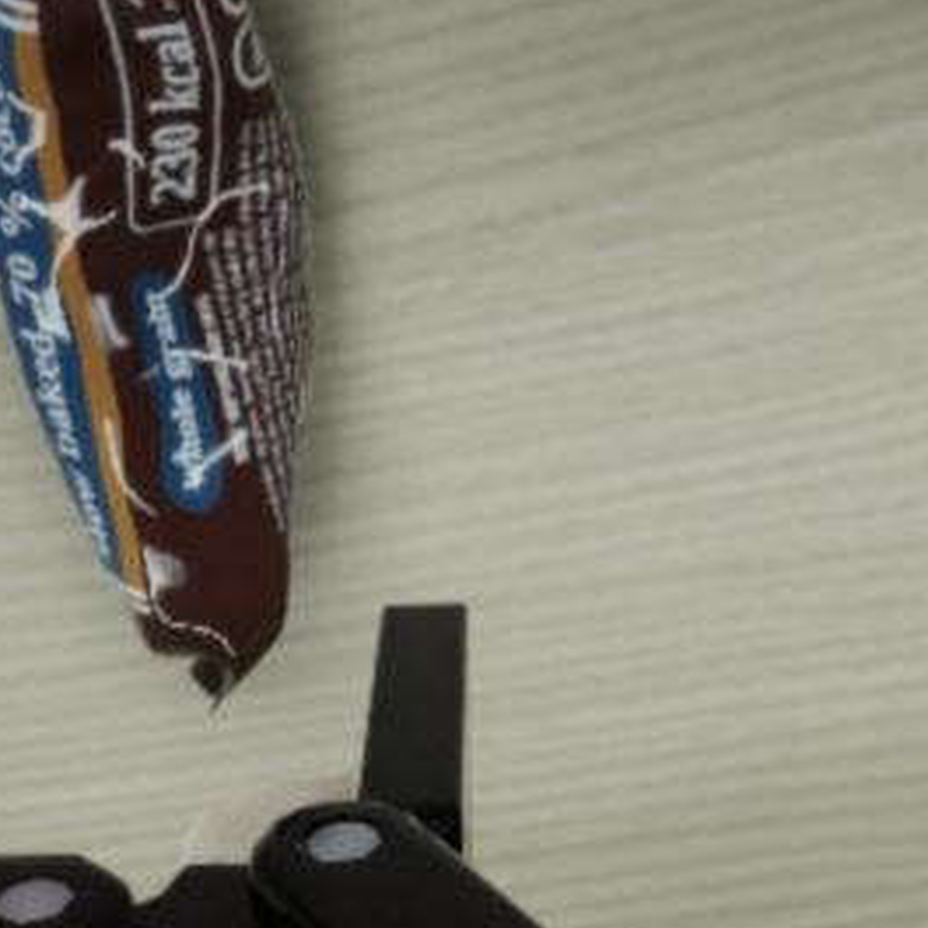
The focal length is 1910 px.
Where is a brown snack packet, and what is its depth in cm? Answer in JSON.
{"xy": [169, 383], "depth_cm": 24.5}
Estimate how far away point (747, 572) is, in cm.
27.7
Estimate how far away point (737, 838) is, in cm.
29.6
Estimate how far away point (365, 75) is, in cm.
24.7
